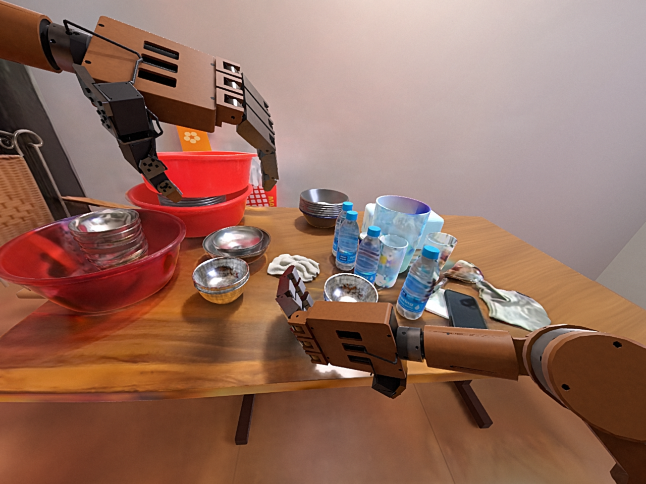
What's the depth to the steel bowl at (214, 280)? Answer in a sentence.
Its depth is about 54.7 centimeters.
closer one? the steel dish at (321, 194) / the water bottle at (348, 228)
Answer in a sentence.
The closer one is the water bottle.
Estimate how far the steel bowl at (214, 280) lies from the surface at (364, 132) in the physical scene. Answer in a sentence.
The distance is about 117.2 centimeters.
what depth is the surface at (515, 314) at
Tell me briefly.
56.1 centimeters, roughly.
